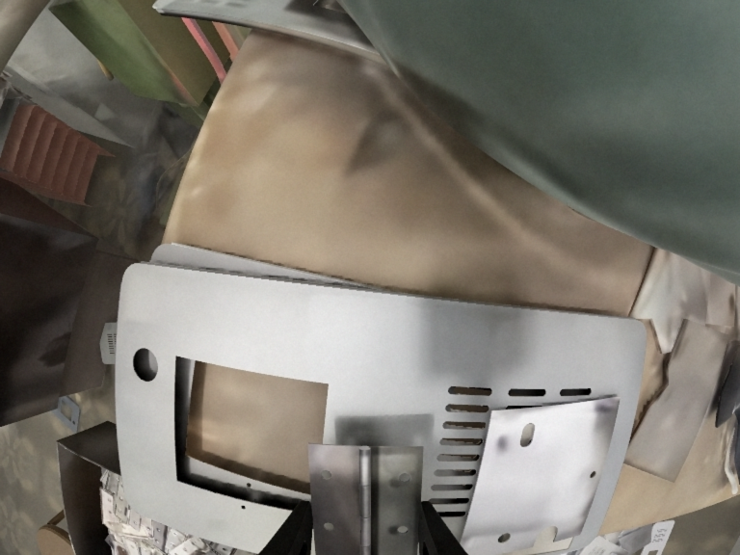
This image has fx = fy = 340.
Is the silver perforated panel at <380, 390> still farther away than 0.023 meters along the line the tool tip is pointing? Answer in JSON.
Answer:
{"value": true}
sideways + vertical offset from gripper axis to the silver perforated panel at <380, 390>
[m] Answer in JSON. Positive means right and down.
Answer:
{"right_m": 0.006, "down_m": -0.029}
If the end effector travels 0.04 meters straight along where it's pointed, does it stop short of the square plate at <563, 470>? Answer in JSON.
Answer:
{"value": false}
Which way should the end effector shift to line up with the square plate at <563, 470>, left or right? Answer in JSON.
Answer:
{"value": "right"}
